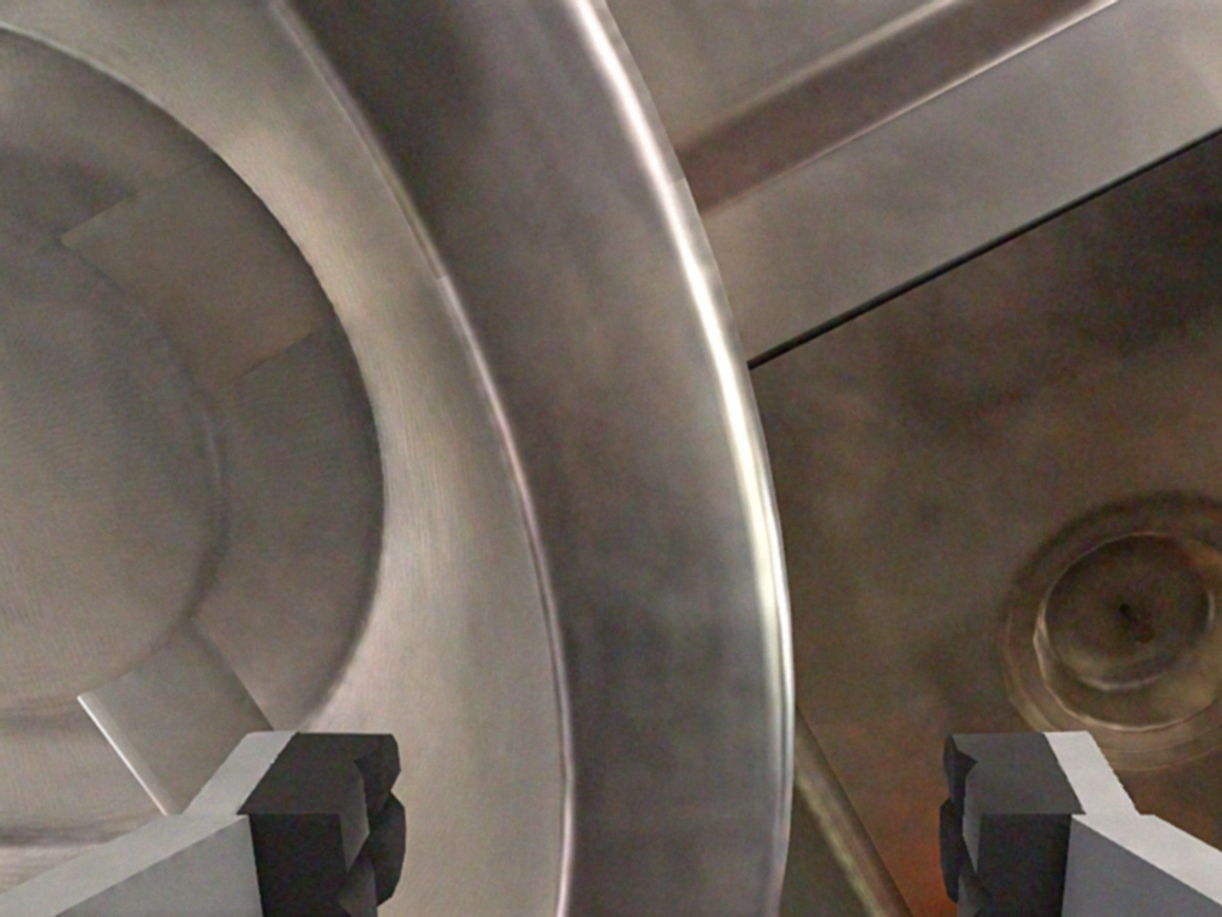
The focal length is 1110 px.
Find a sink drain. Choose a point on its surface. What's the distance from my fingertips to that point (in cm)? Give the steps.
Where the fingertips would meet: at (672, 782), depth ~ 12.2 cm
Sink drain: at (1163, 631), depth ~ 45.6 cm
Ahead = object depth - fingertip depth = 45.6 - 12.2 = 33.4 cm
Right of the fingertips ~ 18.3 cm
Down from the fingertips ~ 3.5 cm
Total distance = sqrt(ahead**2 + right**2 + down**2) = sqrt(33.4**2 + 18.3**2 + 3.5**2) = 38.2 cm
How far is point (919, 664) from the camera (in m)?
0.428
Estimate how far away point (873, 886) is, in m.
0.451
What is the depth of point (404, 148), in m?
0.095
